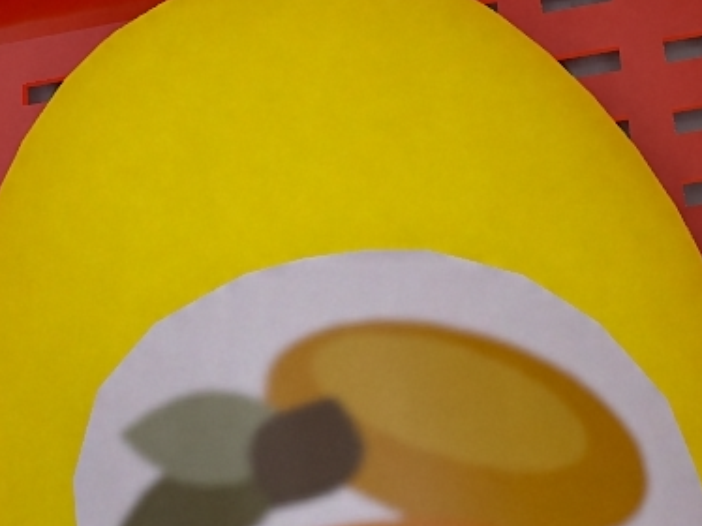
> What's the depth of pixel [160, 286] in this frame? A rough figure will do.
~9cm
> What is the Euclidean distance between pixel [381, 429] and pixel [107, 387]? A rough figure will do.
~2cm
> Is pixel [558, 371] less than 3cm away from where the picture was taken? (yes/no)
no
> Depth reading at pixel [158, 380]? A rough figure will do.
~8cm
